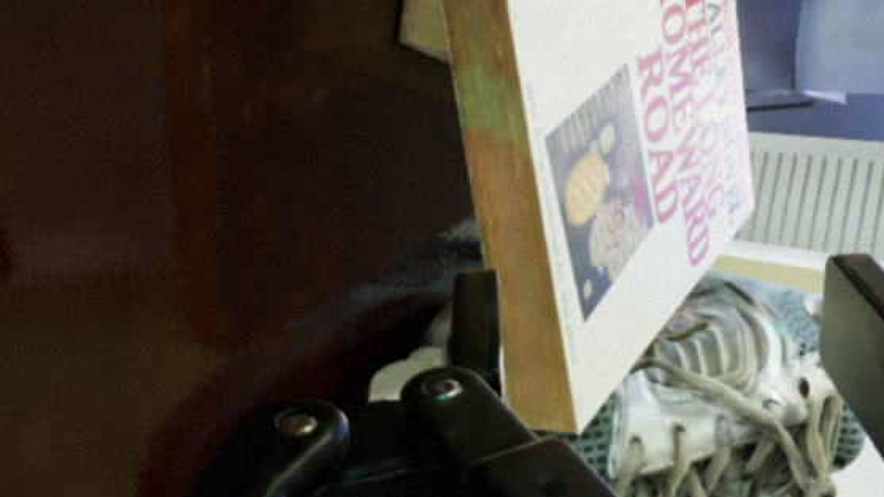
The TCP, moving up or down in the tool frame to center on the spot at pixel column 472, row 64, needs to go 37 mm up.
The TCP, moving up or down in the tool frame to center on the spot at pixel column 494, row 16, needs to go 47 mm up.
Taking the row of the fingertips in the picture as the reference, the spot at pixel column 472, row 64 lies above it.
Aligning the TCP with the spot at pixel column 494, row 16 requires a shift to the left.
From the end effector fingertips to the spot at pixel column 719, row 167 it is 167 mm.
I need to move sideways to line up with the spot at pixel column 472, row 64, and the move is 33 mm left.
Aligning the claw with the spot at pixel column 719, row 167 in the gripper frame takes 51 mm right and 20 mm down.
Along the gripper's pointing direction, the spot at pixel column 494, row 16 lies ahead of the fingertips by 45 mm.
